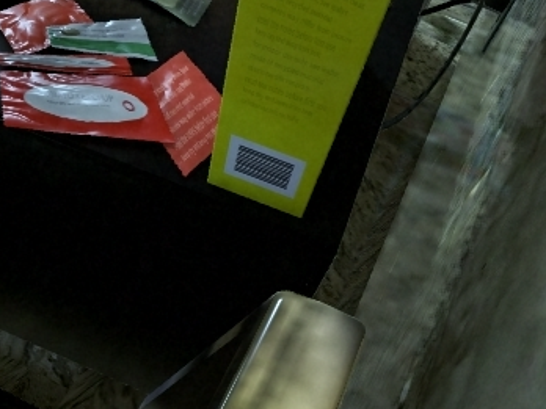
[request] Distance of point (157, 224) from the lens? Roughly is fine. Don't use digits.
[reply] Twenty-nine centimetres
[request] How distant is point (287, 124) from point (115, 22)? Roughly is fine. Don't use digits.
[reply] Fifteen centimetres
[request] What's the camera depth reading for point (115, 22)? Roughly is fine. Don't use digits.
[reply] Thirty-three centimetres
